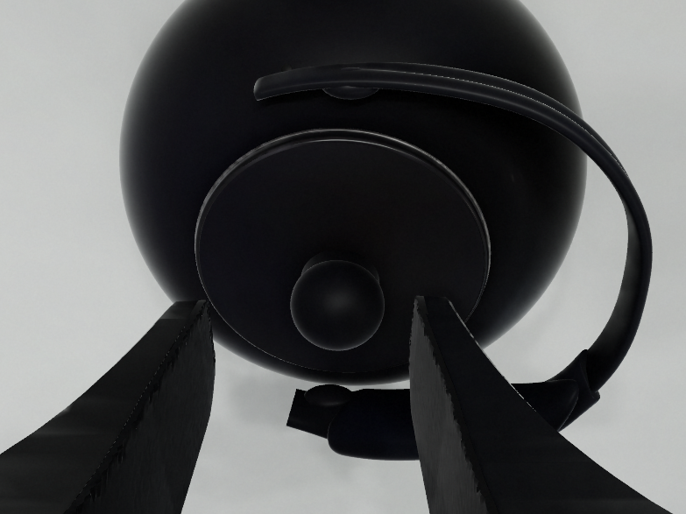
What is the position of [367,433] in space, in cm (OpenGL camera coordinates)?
(0.7, -4.7, -17.1)

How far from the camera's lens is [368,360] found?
0.174 m

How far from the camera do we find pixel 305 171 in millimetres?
141

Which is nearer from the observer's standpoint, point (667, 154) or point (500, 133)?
point (500, 133)

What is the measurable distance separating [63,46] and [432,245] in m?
0.154

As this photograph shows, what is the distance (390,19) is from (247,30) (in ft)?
0.103

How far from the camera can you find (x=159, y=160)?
0.153m

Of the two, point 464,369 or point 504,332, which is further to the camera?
point 504,332

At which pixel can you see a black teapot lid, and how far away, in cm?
(306,254), 15.1 cm

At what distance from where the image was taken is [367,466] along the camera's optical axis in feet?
1.136

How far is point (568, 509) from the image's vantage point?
0.068m

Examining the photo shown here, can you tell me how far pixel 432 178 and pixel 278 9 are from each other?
50 mm

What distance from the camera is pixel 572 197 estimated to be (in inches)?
6.38

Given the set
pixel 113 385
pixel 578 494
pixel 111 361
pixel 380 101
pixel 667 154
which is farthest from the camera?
pixel 111 361

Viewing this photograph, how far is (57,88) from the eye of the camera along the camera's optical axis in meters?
0.230

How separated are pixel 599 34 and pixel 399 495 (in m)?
0.262

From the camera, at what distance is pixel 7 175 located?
9.96 inches

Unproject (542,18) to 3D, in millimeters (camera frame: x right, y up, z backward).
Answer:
(64, 77, -205)
